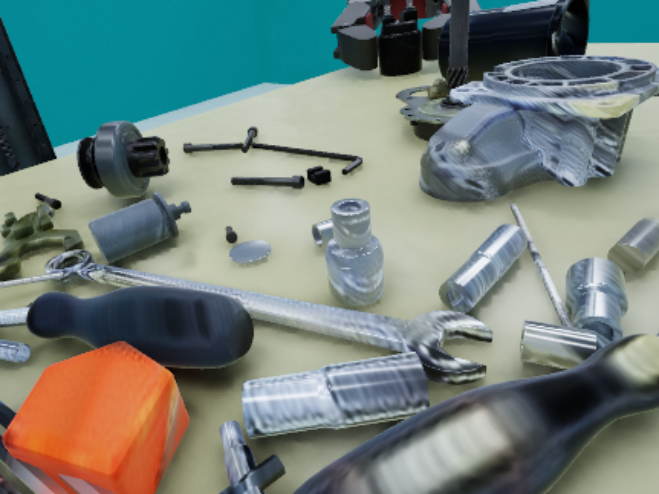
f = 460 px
Q1. Between the grey cast housing at (512, 117) and the silver combination wrench at (427, 337), which is nearer the lens?
A1. The silver combination wrench

Q2. Judge whether the grey pinion clutch drive at (124, 155) lies more than 70 cm away from the camera. (Y/N)
A2. N

Q3. The black solenoid at (392, 42) closer than the long silver socket at (387, 399)? (Y/N)
A3. N

Q4. Say the depth of the spot at (294, 117). In cm, please.
A4. 44.9 cm

Q5. Less than 18 cm from the camera: is that where the spot at (279, 444) is? (Y/N)
A5. Y

Q6. From where the camera sits, does the spot at (436, 369) lie nearer than the spot at (626, 188)? (Y/N)
A6. Y

Q7. Estimate the extra distance from the camera to the spot at (211, 375) compared with the spot at (317, 435). In cm, please.
A7. 2.4 cm

